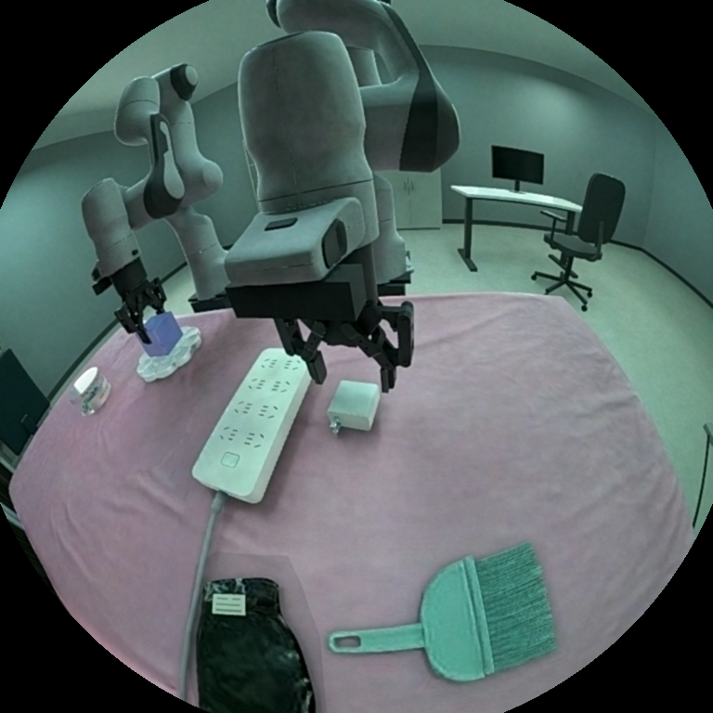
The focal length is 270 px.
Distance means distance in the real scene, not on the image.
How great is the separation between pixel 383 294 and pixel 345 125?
483mm

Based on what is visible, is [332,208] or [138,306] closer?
[332,208]

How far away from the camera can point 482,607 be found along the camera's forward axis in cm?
13.0

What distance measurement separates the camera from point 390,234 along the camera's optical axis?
0.54m

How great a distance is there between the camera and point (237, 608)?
138 mm

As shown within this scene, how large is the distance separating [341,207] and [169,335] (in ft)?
1.64

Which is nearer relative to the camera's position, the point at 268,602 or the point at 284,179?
the point at 284,179

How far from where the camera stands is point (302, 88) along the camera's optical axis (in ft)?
0.31

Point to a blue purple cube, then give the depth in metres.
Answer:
[162, 342], 0.437 metres

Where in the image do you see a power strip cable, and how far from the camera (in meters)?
(203, 558), 0.182 meters

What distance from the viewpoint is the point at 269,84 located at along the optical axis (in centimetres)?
9.1

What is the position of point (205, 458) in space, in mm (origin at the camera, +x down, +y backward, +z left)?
(119, -261, 176)

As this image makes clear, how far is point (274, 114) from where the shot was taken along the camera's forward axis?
10.4 centimetres

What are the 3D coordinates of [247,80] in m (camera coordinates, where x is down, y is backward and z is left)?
(-0.172, -0.090, 0.068)

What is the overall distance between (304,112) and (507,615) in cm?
39.0

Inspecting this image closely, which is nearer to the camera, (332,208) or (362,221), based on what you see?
(332,208)

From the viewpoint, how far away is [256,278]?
0.14m

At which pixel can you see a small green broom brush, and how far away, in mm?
(471, 624), 122 mm

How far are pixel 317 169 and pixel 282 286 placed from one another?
76 millimetres

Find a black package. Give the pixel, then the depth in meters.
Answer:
(273, 635), 0.124 meters

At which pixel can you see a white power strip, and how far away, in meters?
(265, 413), 0.305 meters

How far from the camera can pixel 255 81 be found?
0.09 metres

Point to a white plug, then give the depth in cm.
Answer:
(343, 407), 30.0 cm
